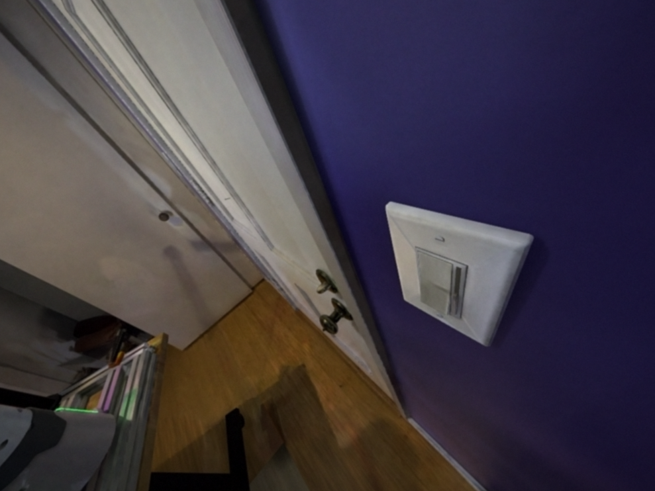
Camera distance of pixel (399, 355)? around 41.7 centimeters
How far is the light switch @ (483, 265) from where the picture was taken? around 11.9 centimeters
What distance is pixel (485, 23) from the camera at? around 7.0 centimeters
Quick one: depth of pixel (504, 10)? around 6.6 centimeters
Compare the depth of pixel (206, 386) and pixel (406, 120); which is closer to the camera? pixel (406, 120)
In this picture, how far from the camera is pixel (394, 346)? around 40.0 centimeters
